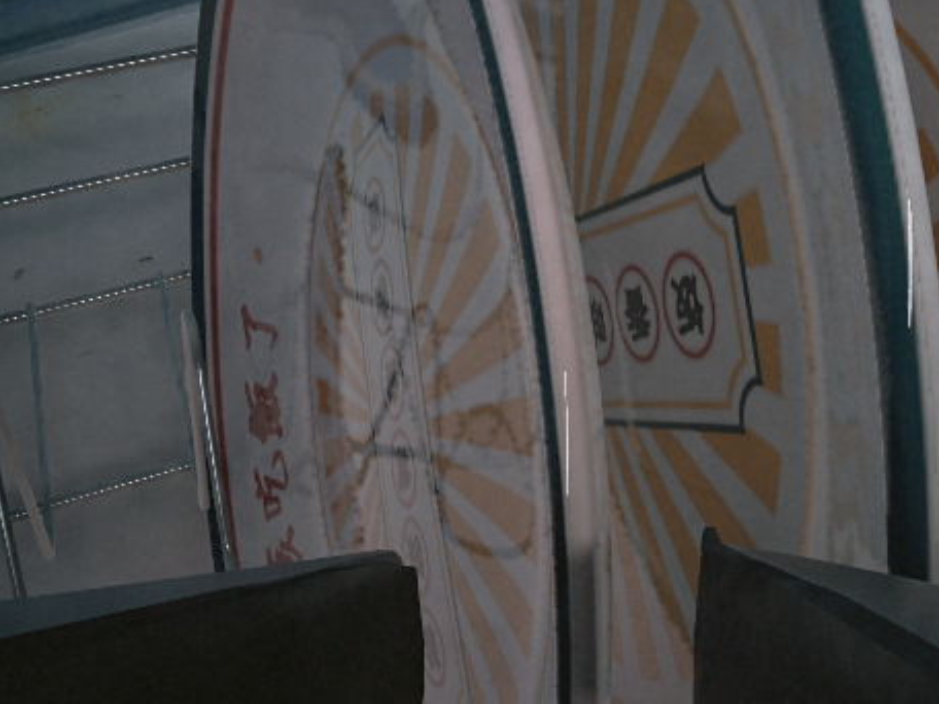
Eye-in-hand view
Prompt: From the wrist camera view, how far is the metal wire dish rack @ <194, 353> from the fingertips? Answer in a sentence.
Response: From the end effector fingertips to the metal wire dish rack @ <194, 353> it is 0.111 m.

Prompt: What distance along the pointing axis separates the jaws from the spot at pixel <40, 155>? Answer in a sentence.
Response: The spot at pixel <40, 155> lies ahead of the gripper tips, along the gripper axis, by 0.270 m.

Prompt: Aligning with the spot at pixel <40, 155>. Lateral correction? Vertical correction? Answer in a sentence.
Response: For the TCP to aim directly at the spot at pixel <40, 155>, the required in-plane correction is 0.179 m left and 0.021 m up.

